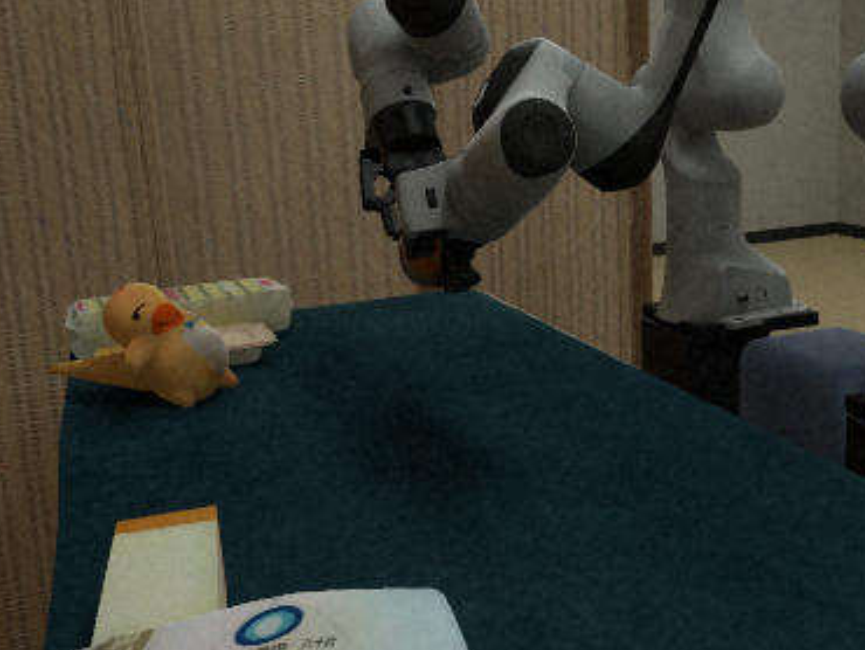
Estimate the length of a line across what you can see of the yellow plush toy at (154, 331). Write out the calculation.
True size ≈ 12.7 cm
Edges: (140, 390), (164, 294)
Size in the image = √((164 − 140)² + (390 − 294)²) = 99 px
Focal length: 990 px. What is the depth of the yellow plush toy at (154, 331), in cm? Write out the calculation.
Distance from the camera = focal length × true size ÷ size in the image = 990 × 12.7 ÷ 99 = 127.0 cm
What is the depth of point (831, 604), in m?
0.71
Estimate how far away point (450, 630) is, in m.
0.52
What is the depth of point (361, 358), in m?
1.40
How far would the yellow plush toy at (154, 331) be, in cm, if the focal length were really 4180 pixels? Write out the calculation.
Distance from the camera = focal length × true size ÷ size in the image = 4180 × 12.7 ÷ 99 = 536.2 cm
